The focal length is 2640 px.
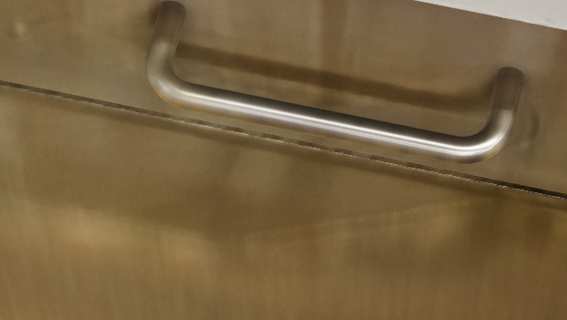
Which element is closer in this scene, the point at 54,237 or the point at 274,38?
the point at 274,38

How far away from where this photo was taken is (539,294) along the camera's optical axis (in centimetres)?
88.8

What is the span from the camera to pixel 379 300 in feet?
3.027

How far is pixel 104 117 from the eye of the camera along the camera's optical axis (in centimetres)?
84.4

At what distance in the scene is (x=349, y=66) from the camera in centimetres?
77.7

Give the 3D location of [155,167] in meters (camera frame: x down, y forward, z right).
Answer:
(0.002, 0.868, -0.042)

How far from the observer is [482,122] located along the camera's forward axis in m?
0.789

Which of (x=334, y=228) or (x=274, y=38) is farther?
(x=334, y=228)

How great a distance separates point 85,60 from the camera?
2.664 ft

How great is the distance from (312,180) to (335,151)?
0.89 inches

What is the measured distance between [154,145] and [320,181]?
0.181ft

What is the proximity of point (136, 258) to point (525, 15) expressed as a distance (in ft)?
0.992

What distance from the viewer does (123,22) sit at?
2.574 feet

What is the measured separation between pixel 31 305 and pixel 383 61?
0.276 meters

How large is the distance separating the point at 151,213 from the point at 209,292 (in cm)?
6.0

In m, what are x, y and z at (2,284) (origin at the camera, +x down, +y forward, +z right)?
(0.047, 0.989, -0.105)

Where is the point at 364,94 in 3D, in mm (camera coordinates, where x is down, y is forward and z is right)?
(-20, 790, 24)

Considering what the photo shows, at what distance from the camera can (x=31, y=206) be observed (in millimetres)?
919

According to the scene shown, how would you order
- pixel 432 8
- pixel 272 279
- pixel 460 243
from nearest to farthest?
pixel 432 8 < pixel 460 243 < pixel 272 279

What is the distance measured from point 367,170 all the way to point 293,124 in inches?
3.50

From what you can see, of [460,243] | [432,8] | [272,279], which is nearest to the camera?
[432,8]

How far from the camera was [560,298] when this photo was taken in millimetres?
887

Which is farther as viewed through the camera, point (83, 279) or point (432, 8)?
point (83, 279)
